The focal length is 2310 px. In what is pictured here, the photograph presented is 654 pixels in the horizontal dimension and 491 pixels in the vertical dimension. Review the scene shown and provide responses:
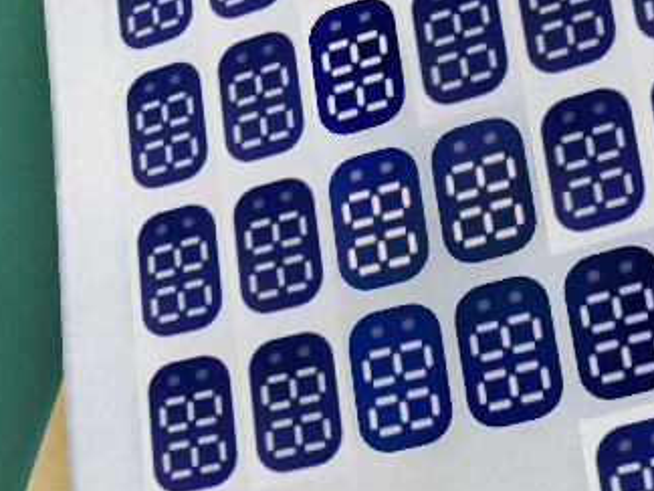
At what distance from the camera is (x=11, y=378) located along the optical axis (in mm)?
335

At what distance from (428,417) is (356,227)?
2.9 centimetres

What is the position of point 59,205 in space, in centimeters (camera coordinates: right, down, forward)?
(-3.9, -0.6, 33.3)

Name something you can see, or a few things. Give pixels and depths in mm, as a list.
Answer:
- dark blue label (400, 378): 303 mm

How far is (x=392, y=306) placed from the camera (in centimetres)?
30.7

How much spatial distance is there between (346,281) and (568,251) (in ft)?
0.10

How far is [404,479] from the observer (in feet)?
0.98

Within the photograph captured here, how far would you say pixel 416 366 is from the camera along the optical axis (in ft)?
0.99

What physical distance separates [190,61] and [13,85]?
0.118 ft

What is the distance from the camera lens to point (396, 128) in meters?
0.32

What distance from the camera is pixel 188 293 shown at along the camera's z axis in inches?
12.56

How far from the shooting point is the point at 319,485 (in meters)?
0.30

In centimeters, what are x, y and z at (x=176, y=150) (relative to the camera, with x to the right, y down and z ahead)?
(-2.1, -1.4, 32.8)

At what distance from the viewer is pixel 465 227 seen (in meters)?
0.31

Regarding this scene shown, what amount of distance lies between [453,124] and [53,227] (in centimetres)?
6.6
